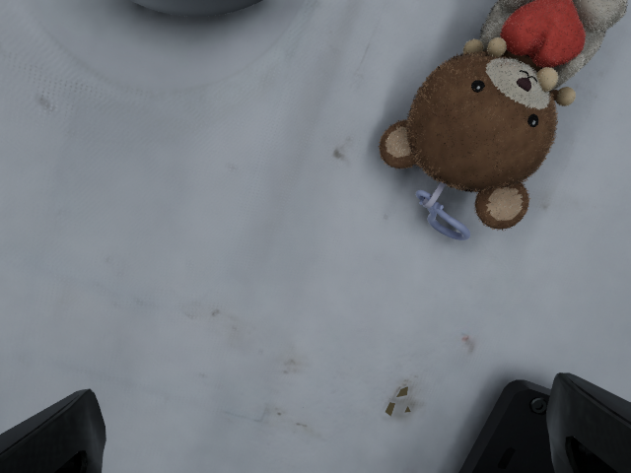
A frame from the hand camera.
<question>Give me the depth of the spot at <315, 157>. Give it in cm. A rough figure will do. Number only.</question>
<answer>24</answer>
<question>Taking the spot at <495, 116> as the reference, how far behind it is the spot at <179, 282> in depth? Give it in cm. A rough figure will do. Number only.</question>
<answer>7</answer>
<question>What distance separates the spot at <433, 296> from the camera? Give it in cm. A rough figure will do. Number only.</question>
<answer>26</answer>
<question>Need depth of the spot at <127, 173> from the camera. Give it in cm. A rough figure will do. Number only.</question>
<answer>24</answer>
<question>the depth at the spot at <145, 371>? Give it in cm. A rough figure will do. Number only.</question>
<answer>26</answer>
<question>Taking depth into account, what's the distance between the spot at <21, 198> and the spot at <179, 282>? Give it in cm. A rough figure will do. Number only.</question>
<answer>9</answer>
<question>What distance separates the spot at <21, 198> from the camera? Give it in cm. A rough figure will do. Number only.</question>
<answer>24</answer>
